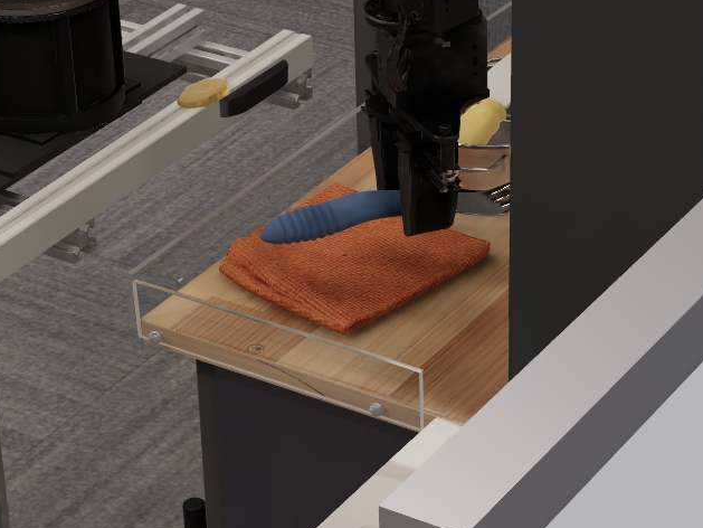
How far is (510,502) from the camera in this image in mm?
485

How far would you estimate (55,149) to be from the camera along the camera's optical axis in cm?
133.4

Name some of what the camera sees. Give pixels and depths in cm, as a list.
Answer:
- fork (305,224): 117.7 cm

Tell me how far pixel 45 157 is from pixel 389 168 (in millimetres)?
223

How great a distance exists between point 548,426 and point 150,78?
92.6 centimetres

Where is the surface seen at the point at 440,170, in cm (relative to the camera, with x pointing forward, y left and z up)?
(114.0, -4.1, 4.2)

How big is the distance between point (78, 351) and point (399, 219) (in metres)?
1.09

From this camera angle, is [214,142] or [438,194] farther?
[214,142]

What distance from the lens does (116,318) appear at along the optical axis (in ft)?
7.72

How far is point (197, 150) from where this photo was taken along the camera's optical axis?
264.9 cm

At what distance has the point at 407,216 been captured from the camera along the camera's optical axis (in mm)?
1178

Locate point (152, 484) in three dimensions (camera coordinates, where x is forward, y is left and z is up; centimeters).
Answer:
(211.4, 16.8, -18.7)

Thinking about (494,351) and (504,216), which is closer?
(494,351)

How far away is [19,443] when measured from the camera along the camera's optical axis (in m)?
2.17

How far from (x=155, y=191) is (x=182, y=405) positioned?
0.41 meters

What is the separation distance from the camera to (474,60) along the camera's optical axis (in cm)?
115.9

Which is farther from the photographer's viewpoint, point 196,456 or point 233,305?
point 196,456

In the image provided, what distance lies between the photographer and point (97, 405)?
222.3 centimetres
